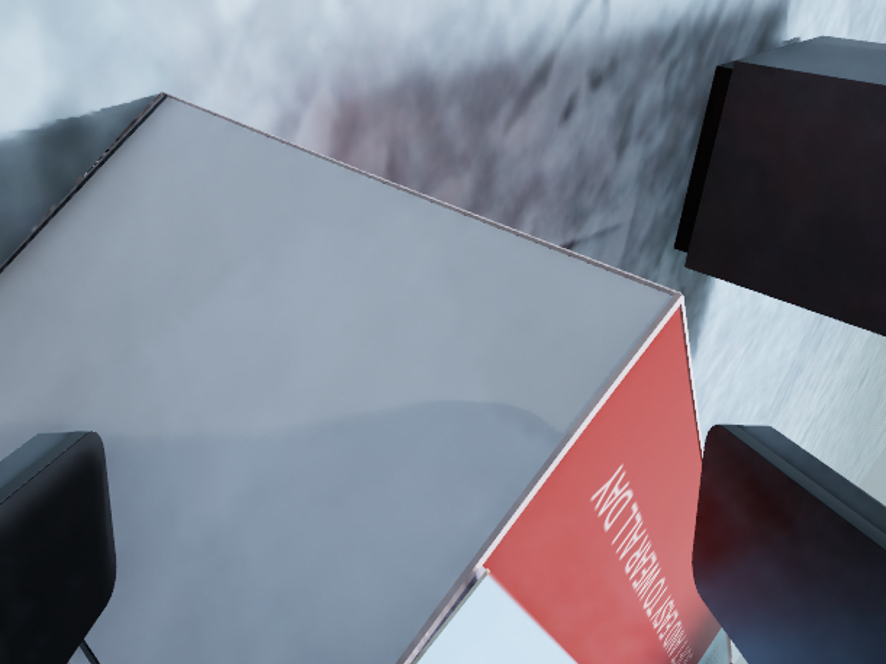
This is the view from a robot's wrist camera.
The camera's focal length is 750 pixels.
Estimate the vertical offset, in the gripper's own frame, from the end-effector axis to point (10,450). The up/down move of the end effector in its own frame that lines it up with point (10,450) is 19 mm down.
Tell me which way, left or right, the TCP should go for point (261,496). To center on point (261,496), the arm must translate left.
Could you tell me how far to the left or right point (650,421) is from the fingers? Seen from the wrist camera, point (650,421) is offset from the fingertips by 45 mm right.
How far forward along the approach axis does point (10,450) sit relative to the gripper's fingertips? Ignoring sideways offset, point (10,450) is ahead of the fingertips along the gripper's axis by 62 mm.
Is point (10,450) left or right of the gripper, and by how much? The arm's lateral step to align the jaws with point (10,450) is 86 mm left.
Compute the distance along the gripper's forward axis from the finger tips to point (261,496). Only counting the approach direction, point (261,496) is forward of the fingertip plane by 28 mm.
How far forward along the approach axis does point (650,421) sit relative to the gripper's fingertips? The approach depth from the fingertips to point (650,421) is about 36 mm.
